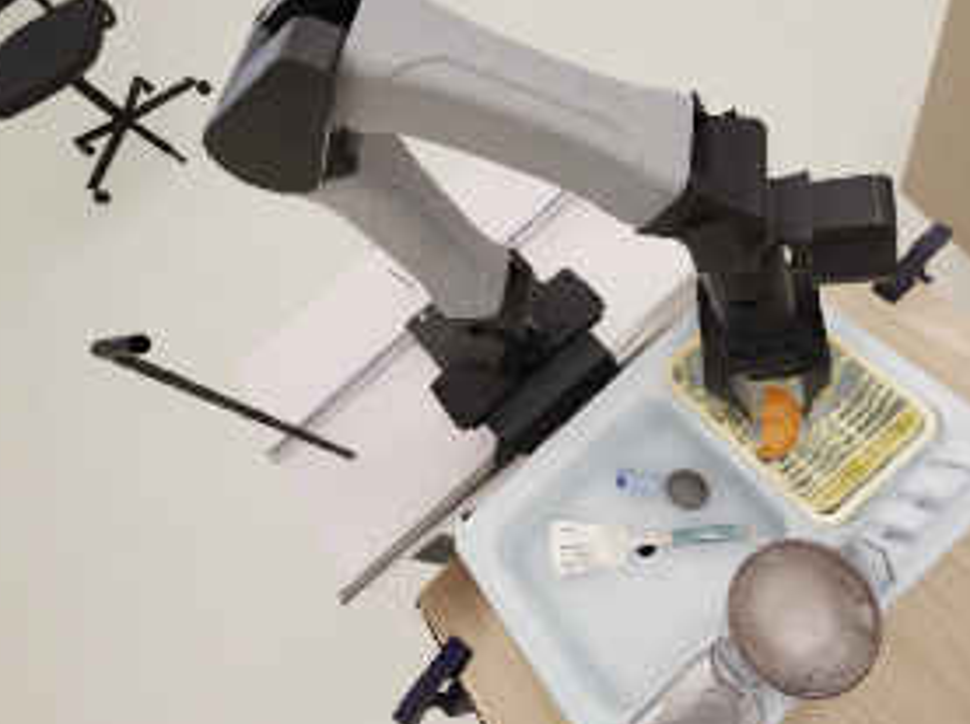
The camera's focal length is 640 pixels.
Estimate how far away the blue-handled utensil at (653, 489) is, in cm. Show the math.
Actual span ≈ 8.1 cm
Opposite edges: (620, 489), (710, 489)
Span in pixels = 710 − 620 = 90 px
Depth = focal length × actual span ÷ span in pixels = 640 × 8.1 ÷ 90 = 57.6 cm
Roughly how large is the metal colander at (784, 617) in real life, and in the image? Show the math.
Actual span ≈ 9.9 cm
Opposite edges: (728, 617), (881, 617)
Span in pixels = 881 − 728 = 153 px
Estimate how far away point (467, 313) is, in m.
0.526
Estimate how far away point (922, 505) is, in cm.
47.1
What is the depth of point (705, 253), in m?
0.372
